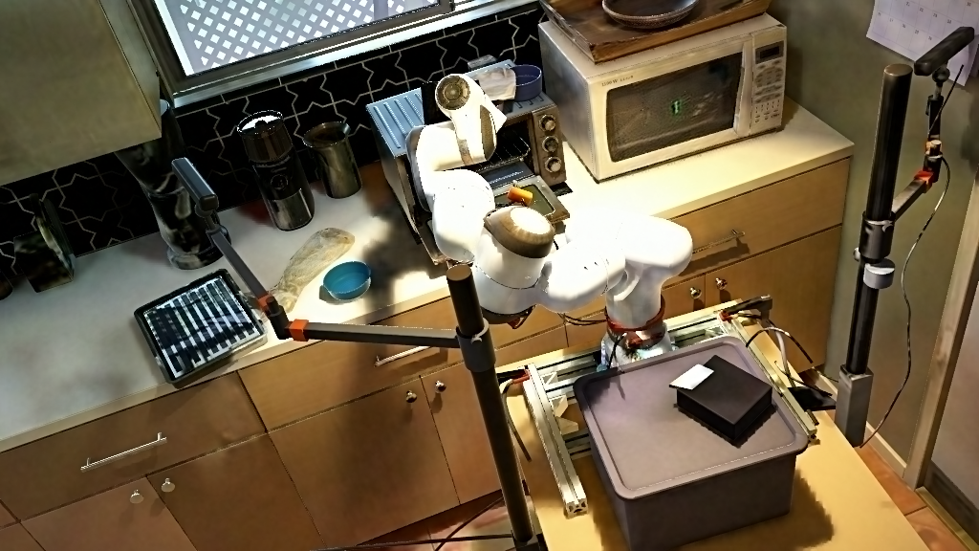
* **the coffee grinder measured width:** 0.4 ft.
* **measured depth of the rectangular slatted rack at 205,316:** 6.6 ft.
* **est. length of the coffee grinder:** 1.1 ft.
